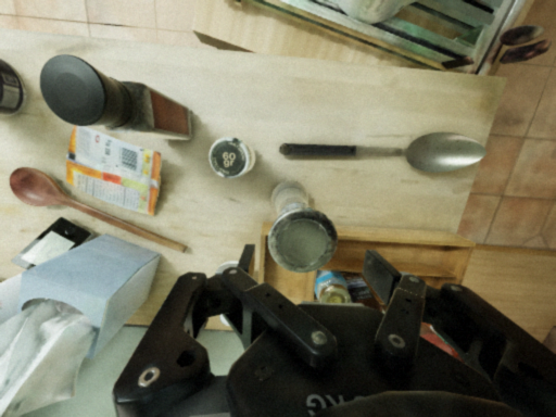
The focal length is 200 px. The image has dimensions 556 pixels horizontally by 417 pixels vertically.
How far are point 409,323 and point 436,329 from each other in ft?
0.186

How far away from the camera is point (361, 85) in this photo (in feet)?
1.051

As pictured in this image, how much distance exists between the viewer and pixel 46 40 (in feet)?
0.990

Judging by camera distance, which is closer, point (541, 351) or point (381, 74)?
point (541, 351)

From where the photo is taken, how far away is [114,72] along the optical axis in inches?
12.33

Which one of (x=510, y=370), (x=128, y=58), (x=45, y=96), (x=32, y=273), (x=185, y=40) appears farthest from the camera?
(x=185, y=40)

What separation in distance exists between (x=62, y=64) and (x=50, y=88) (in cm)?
2.2

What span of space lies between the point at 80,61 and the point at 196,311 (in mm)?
214

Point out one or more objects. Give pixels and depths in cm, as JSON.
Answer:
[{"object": "pepper grinder", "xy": [302, 228], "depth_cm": 18.0}, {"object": "wooden spoon", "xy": [37, 184], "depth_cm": 35.2}, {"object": "blue tissue box", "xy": [93, 266], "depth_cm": 30.5}, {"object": "metal spoon", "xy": [431, 154], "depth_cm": 34.0}]

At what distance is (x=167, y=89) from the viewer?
0.320 meters

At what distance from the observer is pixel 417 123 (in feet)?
1.102

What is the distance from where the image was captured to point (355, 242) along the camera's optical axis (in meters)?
0.381

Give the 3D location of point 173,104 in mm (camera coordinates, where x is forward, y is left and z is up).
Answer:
(274, 143, 142)

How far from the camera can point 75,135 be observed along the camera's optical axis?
0.990ft

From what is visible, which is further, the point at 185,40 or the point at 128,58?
the point at 185,40

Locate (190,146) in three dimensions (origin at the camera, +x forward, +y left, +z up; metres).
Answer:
(0.342, 0.149, 0.107)

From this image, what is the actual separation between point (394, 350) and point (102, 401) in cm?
46.9

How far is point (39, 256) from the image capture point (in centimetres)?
33.2
